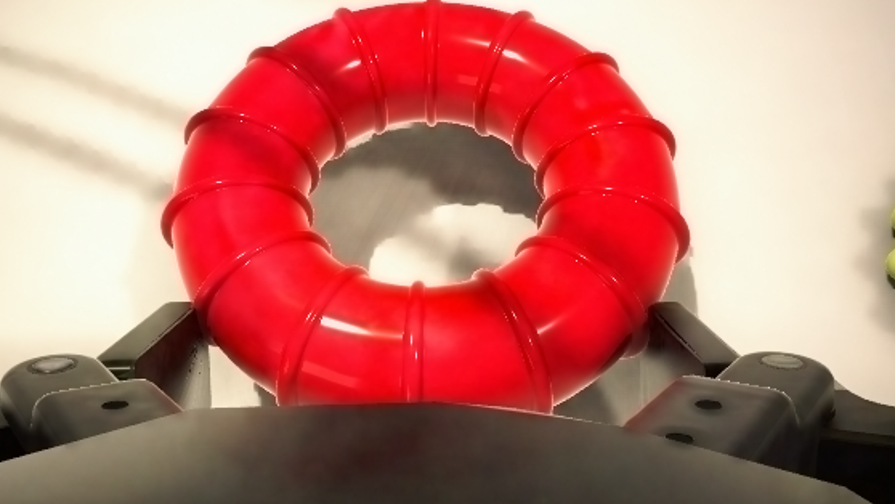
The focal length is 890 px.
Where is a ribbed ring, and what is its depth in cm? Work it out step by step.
Location: (626, 219)
Opposite edges: (173, 195), (679, 210)
Size in pixels = sqrt((679 - 173)^2 + (210 - 195)^2) = 506 px
Physical size: about 8.6 cm
Distance = focal length * physical size / size in pixels = 890 * 8.6 / 506 = 15.1 cm
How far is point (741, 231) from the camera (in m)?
0.192
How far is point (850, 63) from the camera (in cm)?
21.8
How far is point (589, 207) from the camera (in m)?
0.149
